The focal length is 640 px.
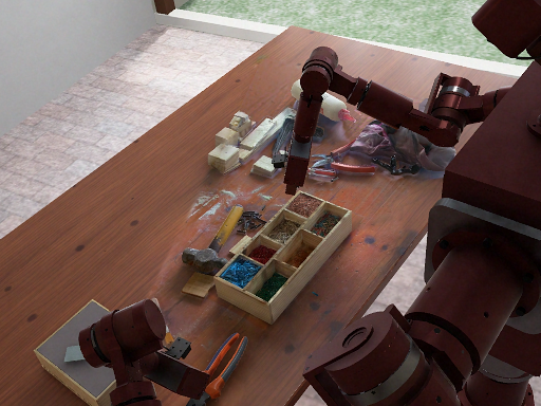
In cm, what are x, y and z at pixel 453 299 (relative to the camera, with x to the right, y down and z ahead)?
(19.2, 10.1, 66.8)

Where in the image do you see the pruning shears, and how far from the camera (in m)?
(337,152), 1.669 m

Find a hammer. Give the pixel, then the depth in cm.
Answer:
(202, 256), 140.1 cm

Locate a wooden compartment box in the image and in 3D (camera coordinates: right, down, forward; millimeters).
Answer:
(302, 276), at (67, 153, 1329)

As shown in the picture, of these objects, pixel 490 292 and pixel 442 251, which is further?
pixel 442 251

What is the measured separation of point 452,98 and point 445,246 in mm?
621

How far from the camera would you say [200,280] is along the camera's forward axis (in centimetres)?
138.9

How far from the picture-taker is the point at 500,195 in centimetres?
72.4

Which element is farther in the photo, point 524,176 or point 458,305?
point 524,176

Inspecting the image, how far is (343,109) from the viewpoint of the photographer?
1.75m

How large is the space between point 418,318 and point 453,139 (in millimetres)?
681

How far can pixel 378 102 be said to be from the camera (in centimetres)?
125.3

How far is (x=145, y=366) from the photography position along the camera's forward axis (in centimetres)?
93.7

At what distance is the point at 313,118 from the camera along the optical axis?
128.8cm

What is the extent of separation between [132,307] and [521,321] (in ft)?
1.60

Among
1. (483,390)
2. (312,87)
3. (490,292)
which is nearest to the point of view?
(490,292)

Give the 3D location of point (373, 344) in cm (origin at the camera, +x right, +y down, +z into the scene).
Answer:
(9.6, 13.2, 59.7)

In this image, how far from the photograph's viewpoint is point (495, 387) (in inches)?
43.08

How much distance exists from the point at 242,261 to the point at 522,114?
0.70 m

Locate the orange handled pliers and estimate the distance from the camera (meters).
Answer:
[209, 388], 1.164 meters

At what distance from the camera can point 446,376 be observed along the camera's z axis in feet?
2.07
